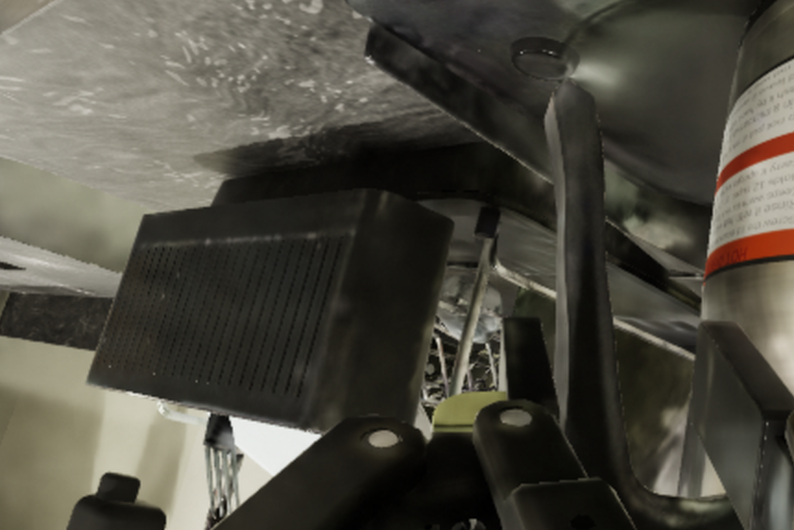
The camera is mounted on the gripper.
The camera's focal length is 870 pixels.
Input: Determine the vertical component, in the gripper camera image, of the utensil at <216, 438>'s offset from the gripper's pointing line.
Output: Looks like 18.2cm down.
Input: Where does the utensil at <216, 438> sit, left or right, with respect to the gripper?
Output: Looks like left.
Input: How far must the arm move sideways so the gripper is aligned with the cutlery holder at <318, 281>?
Output: 9.6cm left or so.
Input: Which way must you shift to be aligned with the spot at pixel <388, 250>: left or right?
Output: Left, judging by the image.
Input: How far is the spot at pixel <558, 348> displaced sideways from the gripper fingers?
Output: Just about 0.4cm left.
Input: What is the depth gap between the gripper fingertips and the utensil at <216, 438>, along the approach direction only?
Output: About 28.6cm along the axis.
Input: Say the depth of the cutlery holder at <318, 281>.
Output: It's roughly 39.6cm from the lens.
